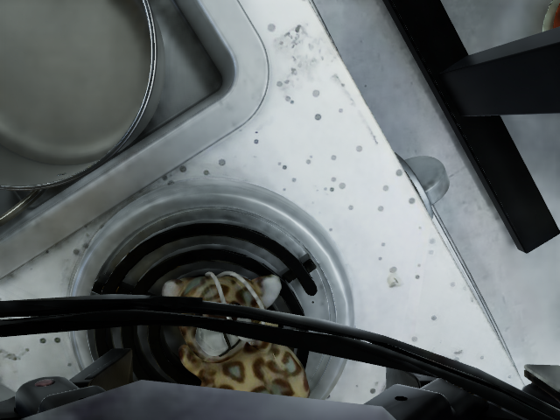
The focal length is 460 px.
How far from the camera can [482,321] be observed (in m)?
0.232

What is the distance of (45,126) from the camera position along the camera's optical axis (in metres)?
0.266

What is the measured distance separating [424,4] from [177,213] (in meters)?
0.651

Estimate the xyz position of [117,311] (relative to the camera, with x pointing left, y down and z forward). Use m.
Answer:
(0.026, 0.016, 0.073)

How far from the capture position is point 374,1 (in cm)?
74.1

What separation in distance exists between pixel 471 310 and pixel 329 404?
0.713 ft

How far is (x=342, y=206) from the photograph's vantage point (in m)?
0.218

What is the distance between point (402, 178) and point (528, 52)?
370 millimetres

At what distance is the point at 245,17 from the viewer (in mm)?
196

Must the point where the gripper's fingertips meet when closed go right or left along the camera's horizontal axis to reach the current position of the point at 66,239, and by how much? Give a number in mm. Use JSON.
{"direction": "left", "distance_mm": 92}

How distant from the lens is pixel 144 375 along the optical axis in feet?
0.686

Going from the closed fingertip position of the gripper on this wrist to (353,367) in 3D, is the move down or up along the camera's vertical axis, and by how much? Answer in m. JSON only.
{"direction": "down", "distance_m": 0.024}

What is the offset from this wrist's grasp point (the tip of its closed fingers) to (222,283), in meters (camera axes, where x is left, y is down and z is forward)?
(0.017, -0.025, 0.021)

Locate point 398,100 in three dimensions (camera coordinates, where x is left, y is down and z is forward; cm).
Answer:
(-19.7, -18.3, 77.1)

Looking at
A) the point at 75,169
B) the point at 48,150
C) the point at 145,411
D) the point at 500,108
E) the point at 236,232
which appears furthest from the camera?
the point at 500,108

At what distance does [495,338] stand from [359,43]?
616 mm

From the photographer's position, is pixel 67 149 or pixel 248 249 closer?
pixel 248 249

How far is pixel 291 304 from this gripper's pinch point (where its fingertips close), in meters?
0.044

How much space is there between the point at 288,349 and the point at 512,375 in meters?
0.131

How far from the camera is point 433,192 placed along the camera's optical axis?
0.253 meters

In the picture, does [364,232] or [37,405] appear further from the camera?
[364,232]

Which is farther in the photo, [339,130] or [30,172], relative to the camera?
[30,172]

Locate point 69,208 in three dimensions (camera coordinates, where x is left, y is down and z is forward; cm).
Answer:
(9.4, -0.1, 20.8)

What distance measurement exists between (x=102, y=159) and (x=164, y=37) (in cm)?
9.1

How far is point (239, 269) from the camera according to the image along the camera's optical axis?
0.214m

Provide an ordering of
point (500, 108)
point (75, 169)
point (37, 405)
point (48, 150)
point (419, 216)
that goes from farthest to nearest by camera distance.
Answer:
point (500, 108)
point (48, 150)
point (75, 169)
point (419, 216)
point (37, 405)

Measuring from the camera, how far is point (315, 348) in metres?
0.074
